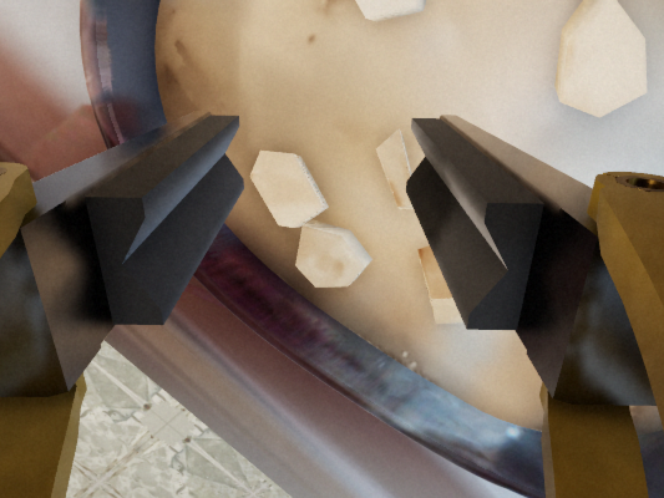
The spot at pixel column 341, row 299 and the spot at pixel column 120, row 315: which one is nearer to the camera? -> the spot at pixel column 120, row 315
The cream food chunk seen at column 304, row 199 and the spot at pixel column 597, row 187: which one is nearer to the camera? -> the spot at pixel column 597, row 187
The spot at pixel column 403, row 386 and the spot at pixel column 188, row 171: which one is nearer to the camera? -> the spot at pixel column 188, row 171
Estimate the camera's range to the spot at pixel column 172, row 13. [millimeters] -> 207 mm
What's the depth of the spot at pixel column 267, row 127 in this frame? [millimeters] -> 222 mm
